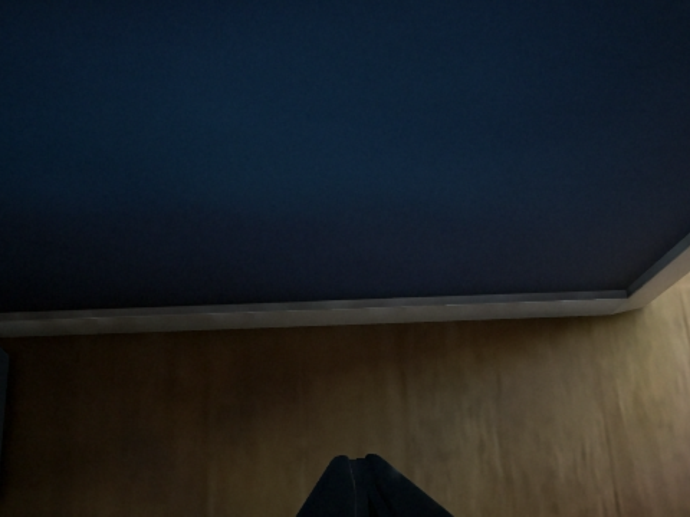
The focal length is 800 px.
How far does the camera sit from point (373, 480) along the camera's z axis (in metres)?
0.080

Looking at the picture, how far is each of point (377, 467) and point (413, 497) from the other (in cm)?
1.4

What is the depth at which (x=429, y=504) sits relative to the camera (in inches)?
2.67

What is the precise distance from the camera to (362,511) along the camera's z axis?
2.67 inches

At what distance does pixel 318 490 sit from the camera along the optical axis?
0.074 metres

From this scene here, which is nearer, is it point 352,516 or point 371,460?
point 352,516

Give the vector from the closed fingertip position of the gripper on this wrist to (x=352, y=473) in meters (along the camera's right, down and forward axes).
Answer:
(0.000, -0.005, -0.013)

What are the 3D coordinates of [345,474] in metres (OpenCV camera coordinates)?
(0.000, 0.022, 0.082)

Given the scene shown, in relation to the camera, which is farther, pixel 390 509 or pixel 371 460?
pixel 371 460

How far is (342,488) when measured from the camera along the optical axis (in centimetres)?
7.5

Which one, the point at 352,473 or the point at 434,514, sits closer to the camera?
the point at 434,514

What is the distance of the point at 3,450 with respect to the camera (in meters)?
1.078

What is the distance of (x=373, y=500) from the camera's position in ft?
0.235

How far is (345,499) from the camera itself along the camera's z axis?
7.1 centimetres

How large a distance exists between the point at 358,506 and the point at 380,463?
18 mm

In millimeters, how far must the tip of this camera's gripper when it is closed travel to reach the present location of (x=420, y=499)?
29

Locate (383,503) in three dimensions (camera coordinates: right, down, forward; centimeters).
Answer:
(0.3, 2.1, 7.0)

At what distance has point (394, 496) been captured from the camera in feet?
0.233

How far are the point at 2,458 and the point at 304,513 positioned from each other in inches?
44.68

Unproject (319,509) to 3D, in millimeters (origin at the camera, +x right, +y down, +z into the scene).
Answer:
(-2, 21, 67)
